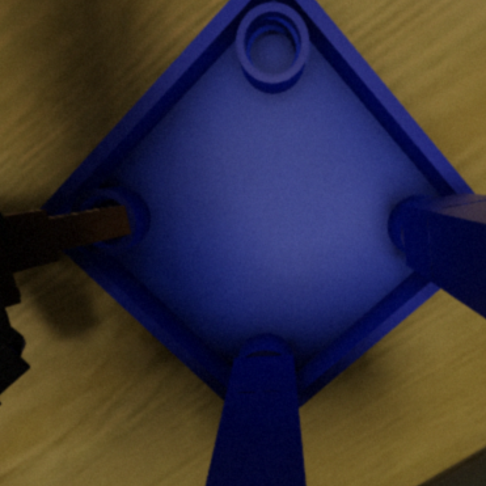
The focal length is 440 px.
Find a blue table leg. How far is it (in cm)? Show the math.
Location: (263, 464)
Edges: (208, 471), (303, 466)
Apparent size = √((303 - 208)² + (471 - 466)²) = 95 px
True size ≈ 2.9 cm
Depth = focal length × true size / apparent size = 440 × 2.9 / 95 = 13.4 cm
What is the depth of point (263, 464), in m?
0.135
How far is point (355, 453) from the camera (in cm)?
27.1
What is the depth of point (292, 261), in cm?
23.7
